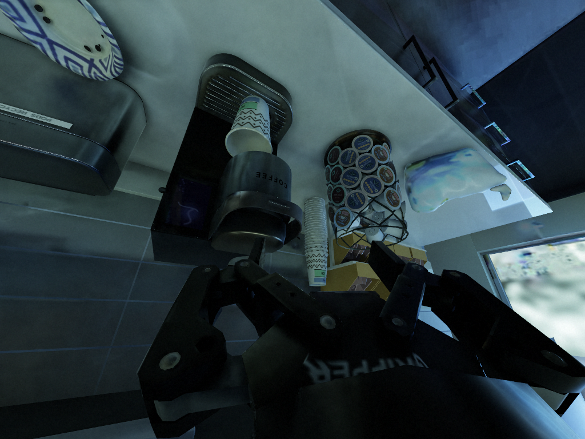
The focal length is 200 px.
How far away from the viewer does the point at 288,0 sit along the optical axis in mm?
305

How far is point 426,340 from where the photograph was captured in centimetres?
7.2

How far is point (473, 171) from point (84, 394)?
108.2 centimetres

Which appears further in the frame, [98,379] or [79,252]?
[79,252]

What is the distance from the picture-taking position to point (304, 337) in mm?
71

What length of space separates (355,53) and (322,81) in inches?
2.87

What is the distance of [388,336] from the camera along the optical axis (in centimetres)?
6.9

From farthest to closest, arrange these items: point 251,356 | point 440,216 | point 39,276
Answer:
point 440,216, point 39,276, point 251,356

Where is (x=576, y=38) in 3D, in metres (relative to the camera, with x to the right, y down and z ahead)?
(1.471, -0.941, 1.014)

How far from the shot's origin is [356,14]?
45.4cm

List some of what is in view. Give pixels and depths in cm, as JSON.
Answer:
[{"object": "coffee pod", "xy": [364, 166], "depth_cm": 45.8}, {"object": "bag", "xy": [466, 177], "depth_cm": 53.9}, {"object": "slatted drip tray", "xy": [220, 86], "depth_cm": 38.2}]

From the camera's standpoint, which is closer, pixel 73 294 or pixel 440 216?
pixel 73 294

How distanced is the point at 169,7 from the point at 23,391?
2.524 ft

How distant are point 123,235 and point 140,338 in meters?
0.28

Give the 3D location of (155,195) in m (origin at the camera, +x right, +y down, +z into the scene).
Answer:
(-0.442, -0.079, 0.632)

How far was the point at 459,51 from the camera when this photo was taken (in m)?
1.07

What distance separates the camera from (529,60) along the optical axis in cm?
110.7

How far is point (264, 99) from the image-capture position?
1.329 ft
